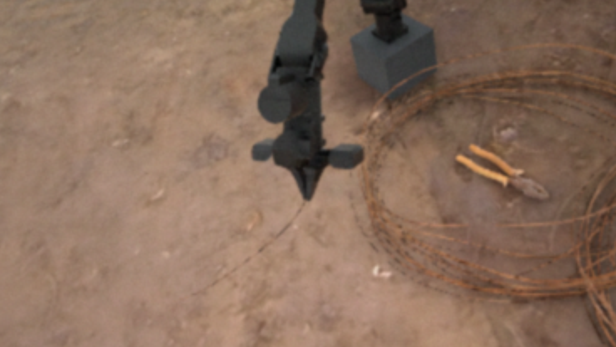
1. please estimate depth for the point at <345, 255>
about 100.6 cm
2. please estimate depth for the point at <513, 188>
about 101.1 cm
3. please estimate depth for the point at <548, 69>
about 118.9 cm
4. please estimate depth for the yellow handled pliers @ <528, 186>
about 97.2 cm
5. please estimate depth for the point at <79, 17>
about 207.3 cm
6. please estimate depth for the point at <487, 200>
about 99.1 cm
